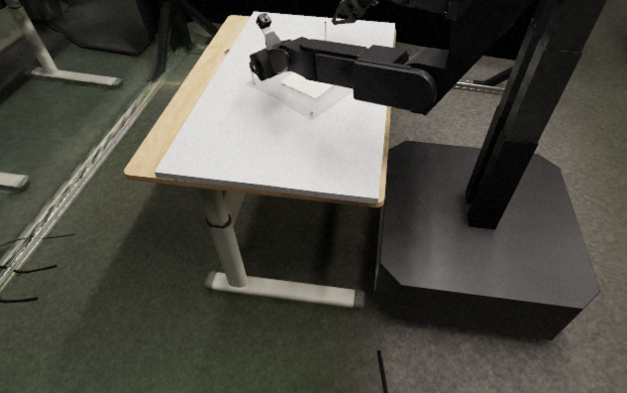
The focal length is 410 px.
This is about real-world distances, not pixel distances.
A straight line from pixel [262, 291] to pixel [402, 181] would be 0.59 m long.
The range offset of pixel [262, 291] beyond pixel [193, 143] is 0.36 m.
Ranking pixel [545, 276] and pixel [475, 73] by depth, the farther comes out as pixel [475, 73].
Taking depth into account, pixel [475, 73] and pixel [545, 276] are 1.46 m apart.
Weighing pixel [66, 360] against pixel [603, 98] for camera distance, the nearer is pixel [66, 360].
The depth of pixel [402, 181] is 1.37 m.
As the crow flies, pixel [66, 360] to pixel [193, 143] is 0.80 m.
